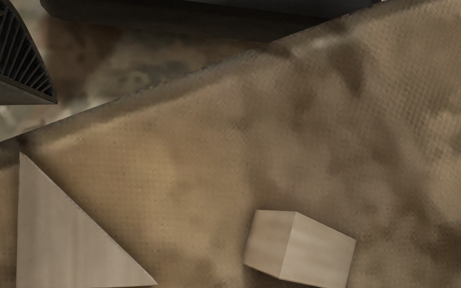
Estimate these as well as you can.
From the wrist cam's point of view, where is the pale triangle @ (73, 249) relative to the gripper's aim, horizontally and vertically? 0.013m right and 0.011m down
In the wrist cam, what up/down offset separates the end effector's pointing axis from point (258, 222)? 0.002m down
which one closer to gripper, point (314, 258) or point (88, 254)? Point (88, 254)
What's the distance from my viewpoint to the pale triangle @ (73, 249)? Roughly 0.197m
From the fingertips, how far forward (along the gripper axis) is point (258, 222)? Roughly 0.047m
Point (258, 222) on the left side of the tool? No
